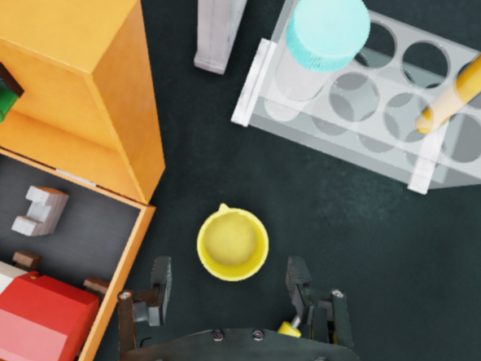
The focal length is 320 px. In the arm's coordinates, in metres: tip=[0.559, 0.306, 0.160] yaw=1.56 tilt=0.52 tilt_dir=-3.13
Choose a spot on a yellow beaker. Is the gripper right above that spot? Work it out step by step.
Yellow beaker: pixel (233, 253)
Where the gripper would land: (224, 253)
Error right in the image ≈ 0.007 m
Error up in the image ≈ 0.000 m
Image right, in the arm's axes = (cos(yaw), sin(yaw)) = (cos(1.56), sin(1.56)) = (0.011, 1.000)
Image up, in the arm's axes = (-sin(yaw), cos(yaw)) = (-1.000, 0.011)
Move = error right * image right + error up * image up = 0.007 * (0.011, 1.000) + 0.000 * (-1.000, 0.011) = (0.000, 0.007) m
Target = tip + move = (0.559, 0.306) + (0.000, 0.007) = (0.559, 0.313) m
Distance to move = sqrt(0.000^2 + 0.007^2) = 0.007 m
Lined up (within 0.02 m)? 0.007 < 0.02, so yes
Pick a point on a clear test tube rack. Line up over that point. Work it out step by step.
Clear test tube rack: pixel (383, 112)
Where the gripper would land: (224, 253)
Error right in the image ≈ 0.093 m
Error up in the image ≈ 0.092 m
Image right, in the arm's axes = (cos(yaw), sin(yaw)) = (cos(1.56), sin(1.56)) = (0.011, 1.000)
Image up, in the arm's axes = (-sin(yaw), cos(yaw)) = (-1.000, 0.011)
Move = error right * image right + error up * image up = 0.093 * (0.011, 1.000) + 0.092 * (-1.000, 0.011) = (-0.091, 0.094) m
Target = tip + move = (0.559, 0.306) + (-0.091, 0.094) = (0.468, 0.400) m
Distance to move = sqrt((-0.091)^2 + 0.094^2) = 0.131 m
Lined up before the move (within 0.02 m)? 0.131 >= 0.02, so no
